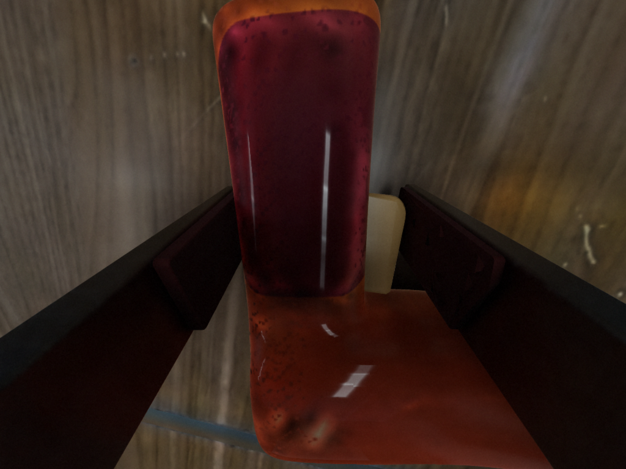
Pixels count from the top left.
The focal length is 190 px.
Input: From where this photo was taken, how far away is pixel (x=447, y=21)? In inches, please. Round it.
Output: About 3 in
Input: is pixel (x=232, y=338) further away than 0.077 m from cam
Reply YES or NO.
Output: YES
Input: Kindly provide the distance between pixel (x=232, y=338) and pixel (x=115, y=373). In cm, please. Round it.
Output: About 10 cm
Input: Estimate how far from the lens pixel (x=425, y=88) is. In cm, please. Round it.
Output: About 8 cm
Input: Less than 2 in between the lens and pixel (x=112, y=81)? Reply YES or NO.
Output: NO
